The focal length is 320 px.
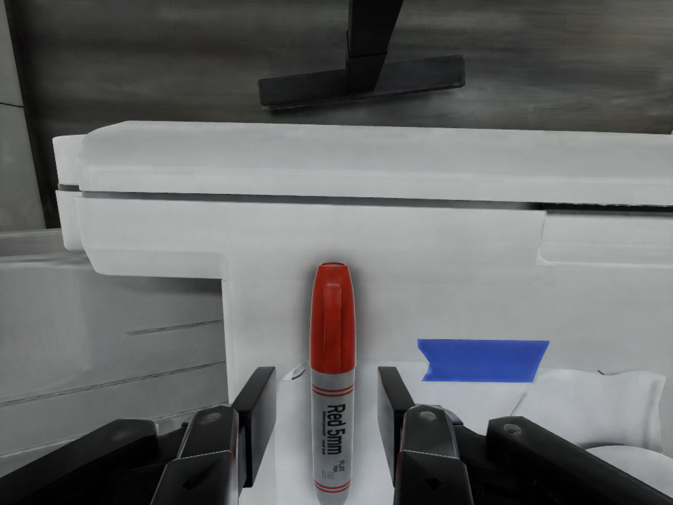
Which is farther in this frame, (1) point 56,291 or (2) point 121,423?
(1) point 56,291

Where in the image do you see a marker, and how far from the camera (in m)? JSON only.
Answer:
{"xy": [332, 396], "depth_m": 0.154}

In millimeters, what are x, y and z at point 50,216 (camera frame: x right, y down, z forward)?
(-1019, -130, 1154)

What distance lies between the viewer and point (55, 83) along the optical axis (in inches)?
41.30

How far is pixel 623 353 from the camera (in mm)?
167

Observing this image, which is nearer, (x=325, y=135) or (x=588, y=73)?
(x=325, y=135)

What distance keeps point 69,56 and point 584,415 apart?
148.3 cm

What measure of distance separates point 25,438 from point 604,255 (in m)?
0.37

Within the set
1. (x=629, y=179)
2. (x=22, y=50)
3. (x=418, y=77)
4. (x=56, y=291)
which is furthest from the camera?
(x=22, y=50)

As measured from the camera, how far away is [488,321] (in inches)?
6.42

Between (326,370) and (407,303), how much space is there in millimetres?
51

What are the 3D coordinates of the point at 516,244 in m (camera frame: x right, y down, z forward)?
(0.085, -0.004, 0.154)

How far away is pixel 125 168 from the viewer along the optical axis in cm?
14.9

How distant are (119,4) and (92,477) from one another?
4.515 ft

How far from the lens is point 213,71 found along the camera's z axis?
3.408ft

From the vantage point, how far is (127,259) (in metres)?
0.16

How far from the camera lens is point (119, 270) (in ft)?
0.54

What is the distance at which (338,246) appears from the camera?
0.508 ft
